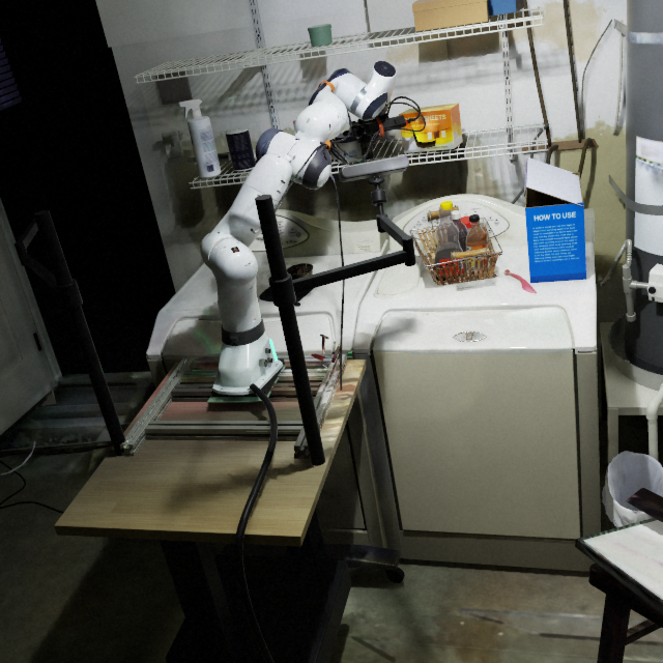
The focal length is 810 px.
Question: Estimate depth: the white spray bottle at (209, 157). I need it in meters.
Answer: 2.86

Question: what is the distance from camera to the spot at pixel (586, 202) minus the distance to the white panel at (438, 373)
I need it in meters.
Answer: 0.64

Question: At what distance from the camera does the spot at pixel (478, 404) appear, in meters?
Answer: 2.36

Question: Give the 3D distance separating the white spray bottle at (209, 157) and the spot at pixel (559, 626). I need it in meters.
Answer: 1.91

Question: What is the depth value of the blue carton at (552, 203), in meters?
Answer: 2.57

Question: quick q: the spot at pixel (6, 351) under 3 metres from the cam? True or false?
Answer: False

Question: Which is farther out, the black cord at (239, 559) or the spot at pixel (559, 626)?
Answer: spot at pixel (559, 626)

